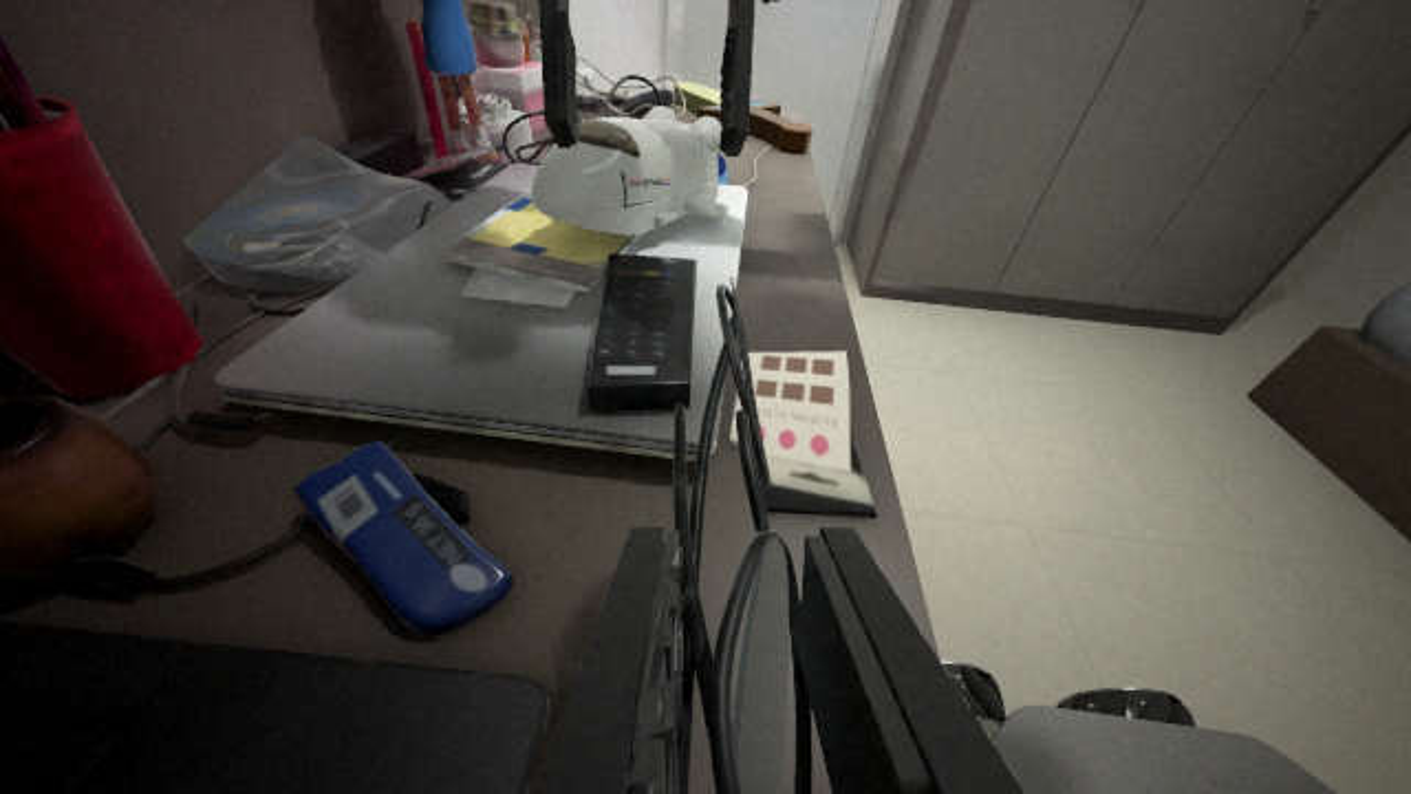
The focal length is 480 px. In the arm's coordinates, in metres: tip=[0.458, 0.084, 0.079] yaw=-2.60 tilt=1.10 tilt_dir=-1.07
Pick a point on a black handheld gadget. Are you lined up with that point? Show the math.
Black handheld gadget: pixel (631, 367)
Spot straight below the gripper: (708, 734)
Error right in the picture: about -0.038 m
Error up in the picture: about 0.140 m
Picture right, in the arm's axes = (cos(yaw), sin(yaw)) = (cos(-2.60), sin(-2.60)) = (-0.857, -0.516)
Picture up, in the arm's axes = (-sin(yaw), cos(yaw)) = (0.516, -0.857)
Move = error right * picture right + error up * picture up = -0.038 * (-0.857, -0.516) + 0.140 * (0.516, -0.857) = (0.105, -0.100) m
New position = tip + move = (0.458, 0.084) + (0.105, -0.100) = (0.563, -0.016) m
Distance to move = sqrt(0.105^2 + (-0.100)^2) = 0.145 m
Lined up (within 0.02 m)? 0.145 >= 0.02, so no
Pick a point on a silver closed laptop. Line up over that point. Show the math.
Silver closed laptop: pixel (508, 356)
Spot straight below the gripper: (708, 734)
Error right in the picture: about -0.109 m
Error up in the picture: about 0.165 m
Picture right, in the arm's axes = (cos(yaw), sin(yaw)) = (cos(-2.60), sin(-2.60)) = (-0.857, -0.516)
Picture up, in the arm's axes = (-sin(yaw), cos(yaw)) = (0.516, -0.857)
Move = error right * picture right + error up * picture up = -0.109 * (-0.857, -0.516) + 0.165 * (0.516, -0.857) = (0.179, -0.085) m
New position = tip + move = (0.458, 0.084) + (0.179, -0.085) = (0.637, -0.001) m
Distance to move = sqrt(0.179^2 + (-0.085)^2) = 0.198 m
Lined up already (within 0.02 m)? 0.198 >= 0.02, so no
